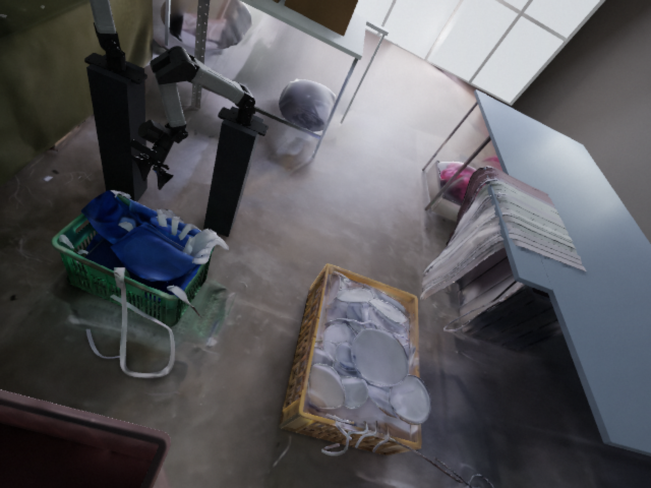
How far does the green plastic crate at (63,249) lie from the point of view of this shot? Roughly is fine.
around 4 feet
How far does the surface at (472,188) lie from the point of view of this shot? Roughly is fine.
around 6 feet
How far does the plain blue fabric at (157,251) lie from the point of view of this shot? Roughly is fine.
around 5 feet
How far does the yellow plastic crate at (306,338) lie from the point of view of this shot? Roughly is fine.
around 5 feet
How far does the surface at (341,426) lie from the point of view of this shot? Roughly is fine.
around 4 feet
